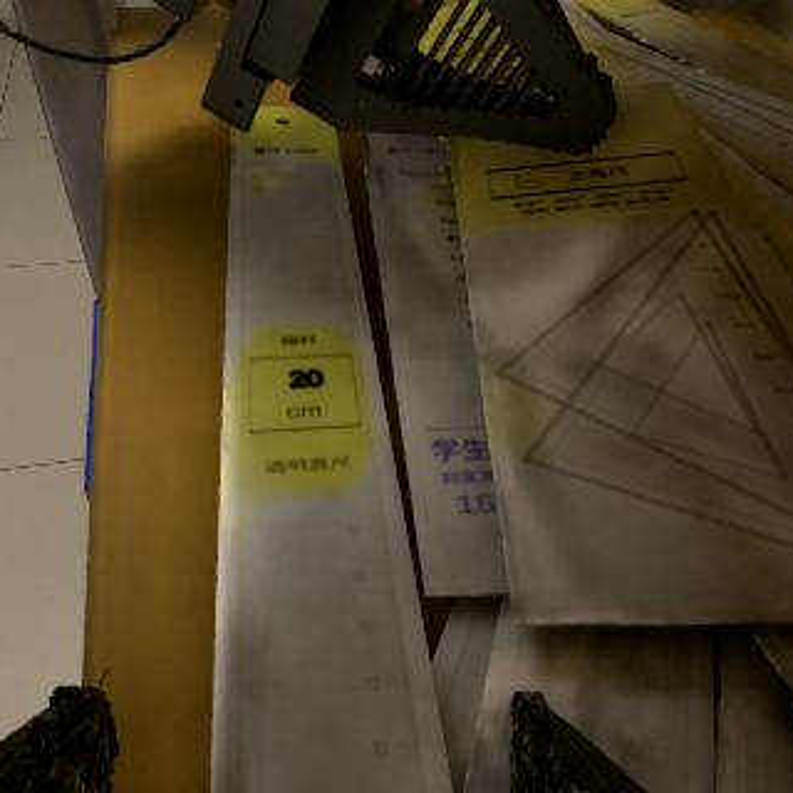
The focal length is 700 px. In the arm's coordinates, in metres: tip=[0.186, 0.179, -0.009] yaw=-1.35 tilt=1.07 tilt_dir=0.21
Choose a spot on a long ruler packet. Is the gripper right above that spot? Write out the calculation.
Long ruler packet: pixel (318, 561)
Spot straight below the gripper: (306, 769)
Offset right in the picture: about 0.000 m
Offset up in the picture: about 0.036 m
Picture right, in the arm's axes = (cos(yaw), sin(yaw)) = (cos(-1.35), sin(-1.35)) = (0.219, -0.976)
Picture up, in the arm's axes = (-sin(yaw), cos(yaw)) = (0.976, 0.219)
Move = offset right * picture right + offset up * picture up = 0.000 * (0.219, -0.976) + 0.036 * (0.976, 0.219) = (0.035, 0.008) m
Goal = tip + move = (0.186, 0.179) + (0.035, 0.008) = (0.221, 0.187) m
Distance to move = sqrt(0.035^2 + 0.008^2) = 0.036 m
Lined up (within 0.02 m)? 0.036 >= 0.02, so no
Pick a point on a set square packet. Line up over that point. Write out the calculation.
Set square packet: pixel (786, 122)
Spot straight below the gripper: (306, 769)
Offset right in the picture: about 0.143 m
Offset up in the picture: about 0.186 m
Picture right, in the arm's axes = (cos(yaw), sin(yaw)) = (cos(-1.35), sin(-1.35)) = (0.219, -0.976)
Picture up, in the arm's axes = (-sin(yaw), cos(yaw)) = (0.976, 0.219)
Move = offset right * picture right + offset up * picture up = 0.143 * (0.219, -0.976) + 0.186 * (0.976, 0.219) = (0.213, -0.099) m
Goal = tip + move = (0.186, 0.179) + (0.213, -0.099) = (0.399, 0.080) m
Distance to move = sqrt(0.213^2 + (-0.099)^2) = 0.235 m
Lined up already (within 0.02 m)? 0.235 >= 0.02, so no
